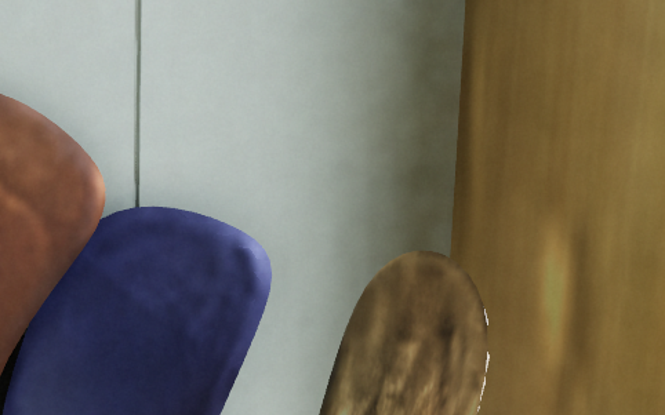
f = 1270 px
How far does the wooden spoon at pixel (438, 330) lie from the point of view of this shot?
A: 55.0 cm
B: 26.3 cm
Answer: B
50 cm — is point (512, 261) closer than that to the camera?
A: Yes
B: No
Answer: A
What distance separates point (151, 367) from the camera?
A: 79.4 cm
B: 128.0 cm
C: 49.3 cm
D: 30.6 cm
Answer: D
What's the distance between point (174, 410) and the wooden spoon at pixel (438, 330)?
A: 4.0 cm
B: 14.5 cm
C: 7.7 cm
Answer: C
What's the straight distance from point (629, 352) over to point (24, 214)?
A: 26.3 cm
B: 44.3 cm
C: 74.6 cm
D: 15.6 cm
Answer: D
Tell me the distance from the viewpoint to point (251, 68).
A: 47.7 cm
B: 32.3 cm
Answer: B
Relative to the camera, is point (337, 106) nearer than point (24, 214)?
A: No
B: Yes
Answer: A
